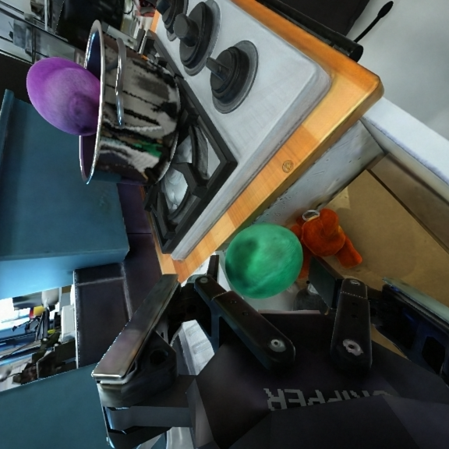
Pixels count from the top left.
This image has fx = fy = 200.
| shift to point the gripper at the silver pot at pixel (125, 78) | 10.4 cm to the left, 13.8 cm up |
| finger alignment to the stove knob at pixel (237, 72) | 2.3 cm to the left, 14.1 cm up |
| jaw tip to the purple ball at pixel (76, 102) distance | 21.1 cm |
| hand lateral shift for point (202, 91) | 5.5 cm to the left |
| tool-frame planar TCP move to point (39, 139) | 27.0 cm to the left, 11.2 cm up |
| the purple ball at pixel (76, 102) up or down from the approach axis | up |
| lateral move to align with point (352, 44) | 7.1 cm to the right |
